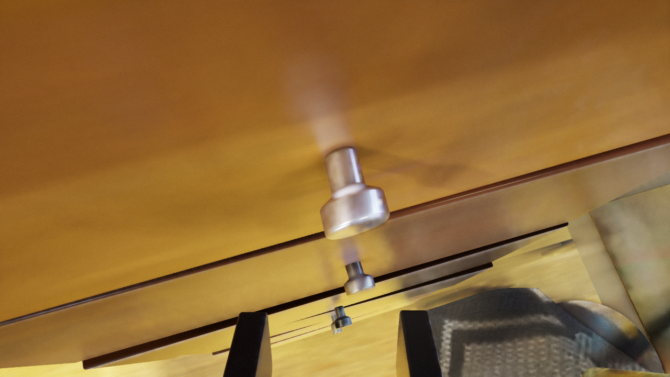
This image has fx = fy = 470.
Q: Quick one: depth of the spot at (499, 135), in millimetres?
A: Maybe 116 millimetres.
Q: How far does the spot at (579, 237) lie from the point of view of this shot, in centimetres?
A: I'd estimate 114.9 centimetres.
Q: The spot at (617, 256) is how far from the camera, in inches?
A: Its depth is about 44.4 inches.
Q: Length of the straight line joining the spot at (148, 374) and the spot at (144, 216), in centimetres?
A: Roughly 109.5 centimetres.
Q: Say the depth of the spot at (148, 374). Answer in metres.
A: About 1.044 metres.
